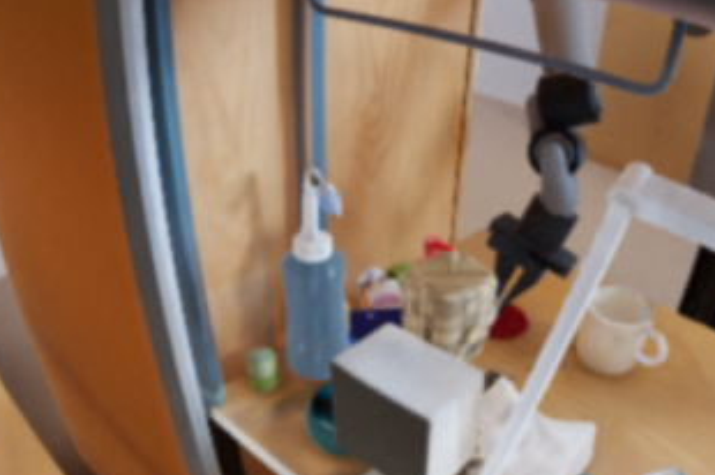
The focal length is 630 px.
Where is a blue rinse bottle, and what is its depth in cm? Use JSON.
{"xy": [328, 330], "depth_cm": 67.7}
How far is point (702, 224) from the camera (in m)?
0.271
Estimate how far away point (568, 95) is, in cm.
60.7
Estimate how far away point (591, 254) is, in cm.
30.2
